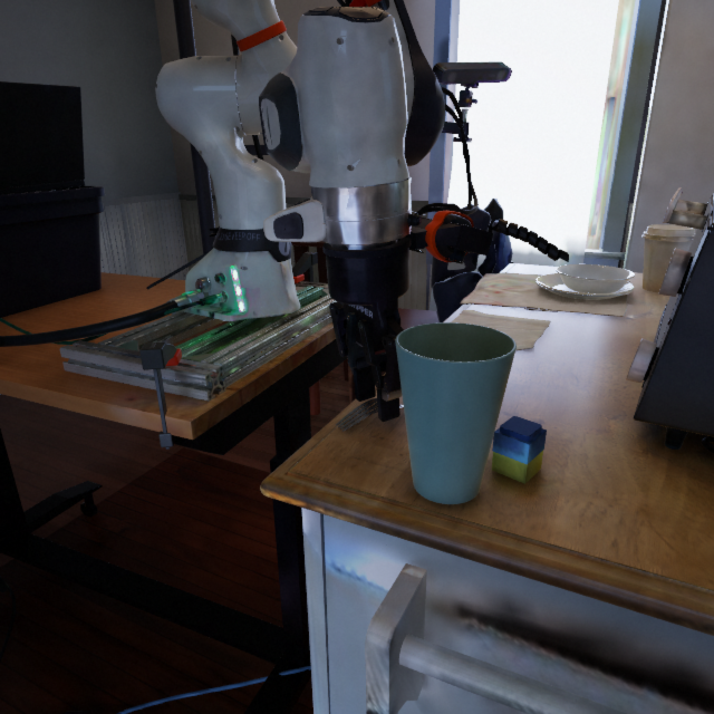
- Does the camera see the white plate at column 559, row 286 at a greater distance than the silver fork at column 369, row 403? Reply YES or NO.
- YES
- How far does the camera sit from the spot at pixel column 509, row 482?
- About 45.2cm
- With the teal cup at column 444, row 393 as zero, what's the depth of the blue yellow toy block at column 515, row 434?
- About 6.8cm
